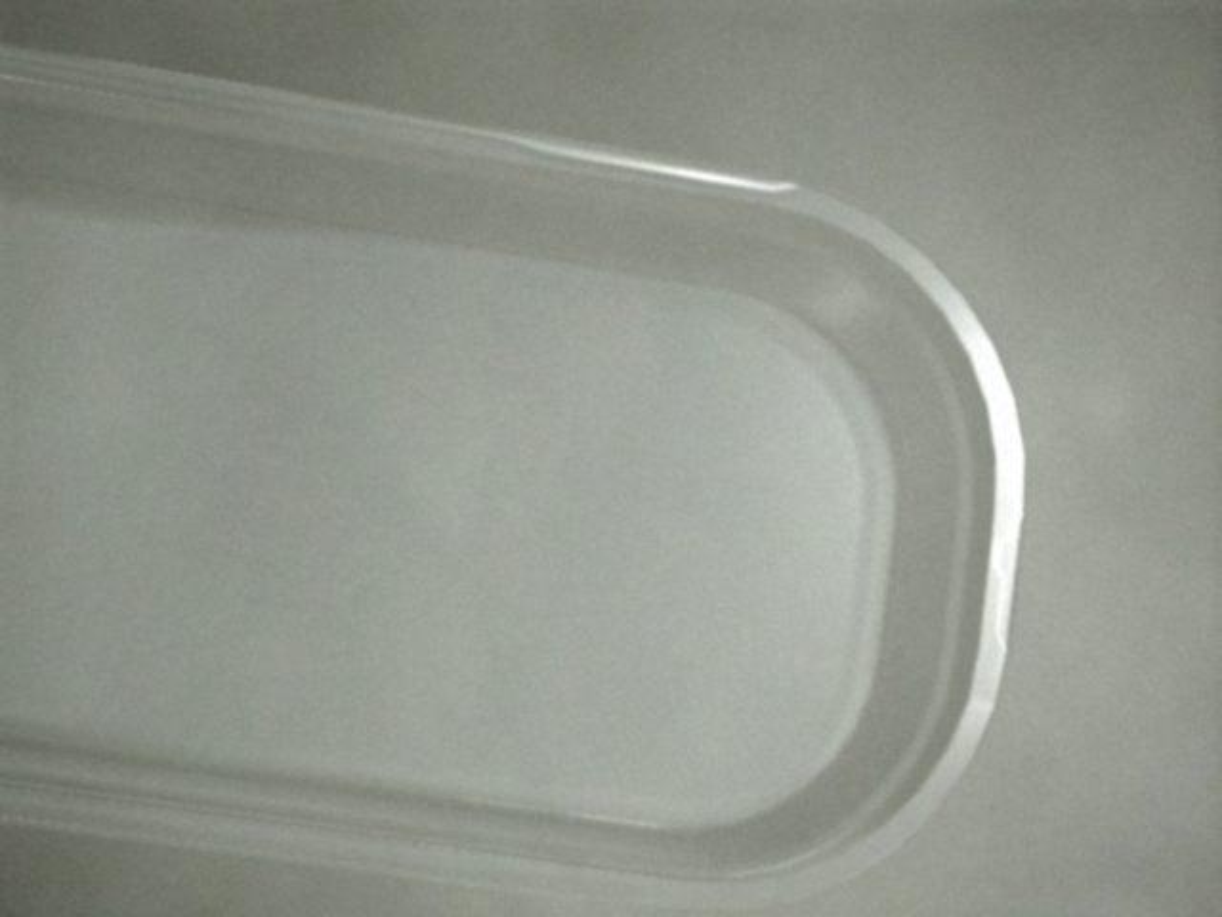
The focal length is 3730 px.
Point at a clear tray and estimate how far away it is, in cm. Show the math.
Pixel: (262, 442)
Edges: (433, 880), (534, 134)
Size in pixels = √((534 - 433)² + (880 - 134)²) = 753 px
Real size ≈ 11.4 cm
Distance = focal length · real size / size in pixels = 3730 · 11.4 / 753 = 56.5 cm
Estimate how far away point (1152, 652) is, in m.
0.613
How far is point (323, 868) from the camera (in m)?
0.584
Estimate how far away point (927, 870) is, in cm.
60.2
